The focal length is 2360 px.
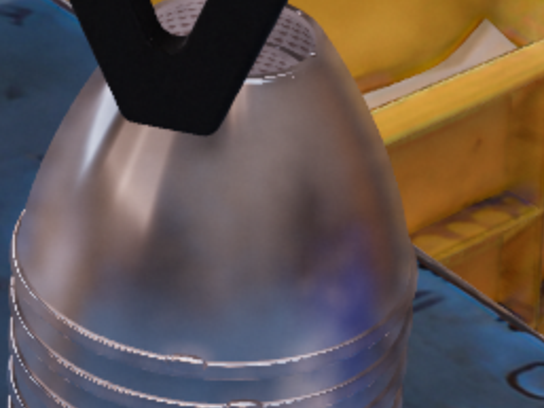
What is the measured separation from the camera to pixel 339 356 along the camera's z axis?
1.279ft

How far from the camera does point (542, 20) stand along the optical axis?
139.8 centimetres

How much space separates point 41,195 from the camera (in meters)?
0.398

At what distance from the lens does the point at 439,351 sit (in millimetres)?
500

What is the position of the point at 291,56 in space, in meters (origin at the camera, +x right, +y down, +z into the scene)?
(0.003, -0.025, 0.403)

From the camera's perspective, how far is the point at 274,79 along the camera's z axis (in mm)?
379

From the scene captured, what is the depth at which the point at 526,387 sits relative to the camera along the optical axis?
491 mm

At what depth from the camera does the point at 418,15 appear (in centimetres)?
139.6

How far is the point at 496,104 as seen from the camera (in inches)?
33.62

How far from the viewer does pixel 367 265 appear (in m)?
0.391
